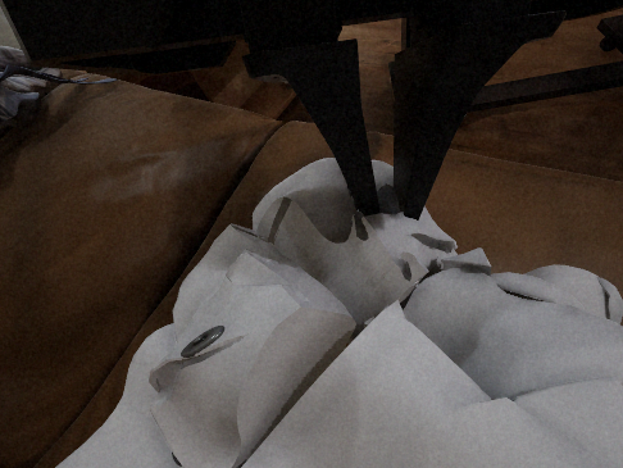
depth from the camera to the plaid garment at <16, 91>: 53 centimetres.
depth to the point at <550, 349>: 7 centimetres.
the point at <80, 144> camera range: 47 centimetres.
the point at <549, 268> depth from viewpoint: 14 centimetres.
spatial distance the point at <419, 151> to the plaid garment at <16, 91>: 76 centimetres.
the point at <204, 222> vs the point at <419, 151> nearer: The point at <419, 151>.
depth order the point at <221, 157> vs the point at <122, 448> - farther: The point at <221, 157>.
